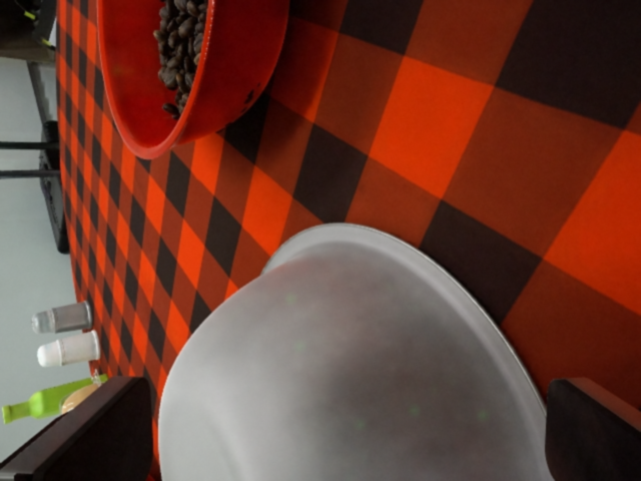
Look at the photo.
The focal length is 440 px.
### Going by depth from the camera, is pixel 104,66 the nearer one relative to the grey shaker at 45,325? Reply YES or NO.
YES

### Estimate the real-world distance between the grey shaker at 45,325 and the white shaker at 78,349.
5.9 centimeters

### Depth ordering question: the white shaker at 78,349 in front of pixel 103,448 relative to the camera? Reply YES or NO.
NO

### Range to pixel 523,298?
13.8 centimeters

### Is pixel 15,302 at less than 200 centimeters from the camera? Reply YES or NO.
YES

